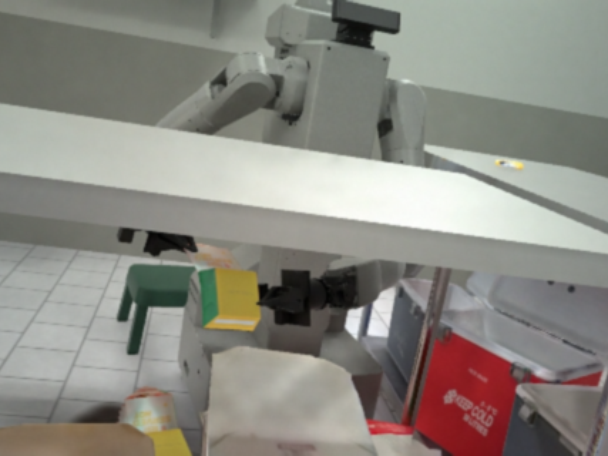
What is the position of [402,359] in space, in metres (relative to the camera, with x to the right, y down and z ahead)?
(0.303, 0.407, 1.965)

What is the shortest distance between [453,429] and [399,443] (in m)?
0.265

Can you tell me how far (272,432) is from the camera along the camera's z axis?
108.6 cm

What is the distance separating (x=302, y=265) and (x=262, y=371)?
47.1 centimetres

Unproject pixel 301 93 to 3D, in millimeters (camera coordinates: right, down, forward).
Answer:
(-7, -335, 1578)

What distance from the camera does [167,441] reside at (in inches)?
49.08

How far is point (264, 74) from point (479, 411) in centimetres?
94.5

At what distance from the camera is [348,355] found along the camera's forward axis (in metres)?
1.841

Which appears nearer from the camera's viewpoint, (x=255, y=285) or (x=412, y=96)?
(x=255, y=285)

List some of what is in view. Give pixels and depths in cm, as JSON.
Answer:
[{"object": "low plastic stool", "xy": [175, 280], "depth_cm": 226.2}]

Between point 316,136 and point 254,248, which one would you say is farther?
point 254,248

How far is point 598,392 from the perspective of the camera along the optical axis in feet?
4.294

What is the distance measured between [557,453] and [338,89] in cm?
91.9

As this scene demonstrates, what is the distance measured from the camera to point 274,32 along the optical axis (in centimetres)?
171.9

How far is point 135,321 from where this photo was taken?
6.995 feet

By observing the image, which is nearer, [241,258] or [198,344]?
[198,344]

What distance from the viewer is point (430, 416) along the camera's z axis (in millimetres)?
1599

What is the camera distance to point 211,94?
1.593 metres
